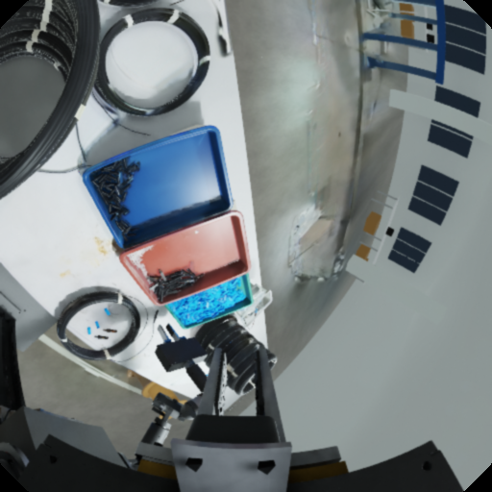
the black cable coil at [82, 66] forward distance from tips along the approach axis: 2.9 cm
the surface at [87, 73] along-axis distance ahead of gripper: 3.7 cm
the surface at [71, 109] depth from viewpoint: 12.4 cm
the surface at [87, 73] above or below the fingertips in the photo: above
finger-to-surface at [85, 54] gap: 27.0 cm
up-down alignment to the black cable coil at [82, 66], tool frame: up: 22.4 cm
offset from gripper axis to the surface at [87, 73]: left: 12.9 cm / up: 21.9 cm
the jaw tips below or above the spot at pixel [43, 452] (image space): above
